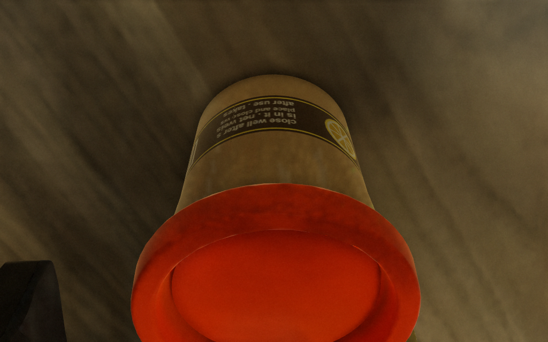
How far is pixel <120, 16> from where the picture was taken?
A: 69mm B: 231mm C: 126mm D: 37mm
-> C: 126mm
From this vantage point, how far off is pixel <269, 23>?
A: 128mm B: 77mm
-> A: 128mm
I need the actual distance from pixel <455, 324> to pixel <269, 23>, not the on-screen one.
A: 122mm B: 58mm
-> A: 122mm
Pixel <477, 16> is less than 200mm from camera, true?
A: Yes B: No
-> A: Yes
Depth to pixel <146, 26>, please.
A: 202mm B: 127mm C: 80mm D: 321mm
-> B: 127mm
